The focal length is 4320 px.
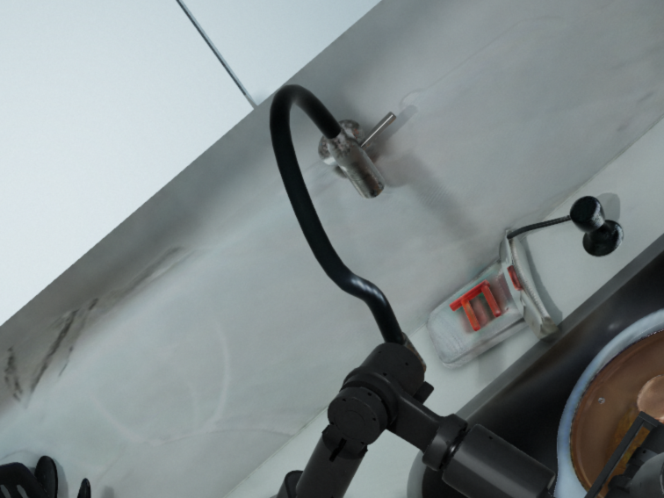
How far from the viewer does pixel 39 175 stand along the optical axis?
3.910 m

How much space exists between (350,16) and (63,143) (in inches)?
12.04

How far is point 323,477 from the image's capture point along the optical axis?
4.210m

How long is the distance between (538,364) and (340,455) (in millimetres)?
624

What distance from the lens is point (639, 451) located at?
4172 millimetres

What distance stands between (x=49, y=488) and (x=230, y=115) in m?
0.762

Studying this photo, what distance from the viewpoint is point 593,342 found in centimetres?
479.6

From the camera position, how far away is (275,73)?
3.999 meters

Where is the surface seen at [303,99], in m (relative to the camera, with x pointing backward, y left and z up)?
(-4.455, 0.029, 0.154)

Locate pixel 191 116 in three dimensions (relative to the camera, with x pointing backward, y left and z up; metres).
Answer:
(-3.972, 0.129, 0.122)

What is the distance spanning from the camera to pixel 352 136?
4.565 meters

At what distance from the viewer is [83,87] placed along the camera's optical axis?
3881 millimetres

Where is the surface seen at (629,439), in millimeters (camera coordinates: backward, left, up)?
(-4181, -288, -185)

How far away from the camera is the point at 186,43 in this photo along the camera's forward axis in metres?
3.919

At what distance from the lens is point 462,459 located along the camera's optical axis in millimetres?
4159
